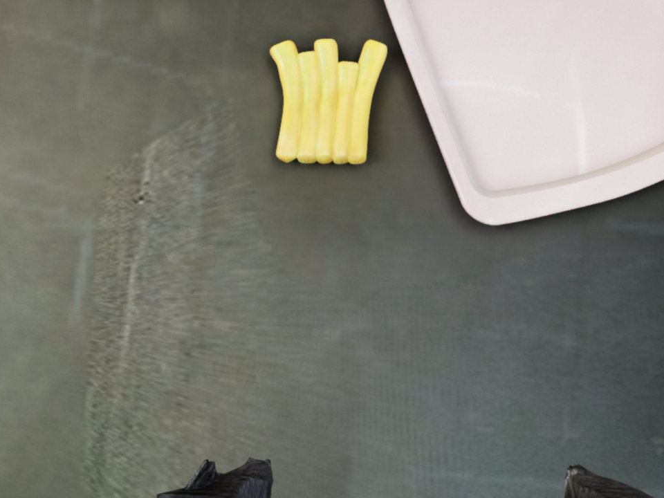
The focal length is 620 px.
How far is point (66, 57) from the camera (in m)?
0.306
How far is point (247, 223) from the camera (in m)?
0.298
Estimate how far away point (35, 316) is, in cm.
29.3
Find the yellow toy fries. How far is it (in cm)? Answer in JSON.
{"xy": [313, 116], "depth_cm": 29.0}
